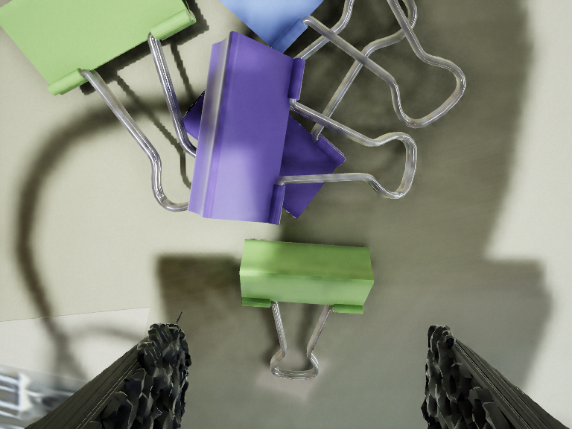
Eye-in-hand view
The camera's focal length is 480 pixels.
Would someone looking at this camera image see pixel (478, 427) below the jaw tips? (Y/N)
Y.
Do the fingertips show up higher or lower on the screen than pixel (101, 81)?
The fingertips are lower in the image.
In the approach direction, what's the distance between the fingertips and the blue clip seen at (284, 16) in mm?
It's 22 millimeters.
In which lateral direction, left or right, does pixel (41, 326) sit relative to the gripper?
Left, no doubt.
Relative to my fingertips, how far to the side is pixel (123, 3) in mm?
Approximately 34 millimeters to the left.
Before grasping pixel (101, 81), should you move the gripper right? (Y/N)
N.
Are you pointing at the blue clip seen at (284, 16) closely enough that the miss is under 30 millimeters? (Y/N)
N.
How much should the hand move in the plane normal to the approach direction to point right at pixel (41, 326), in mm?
Shift 77 millimeters to the left and 25 millimeters down.
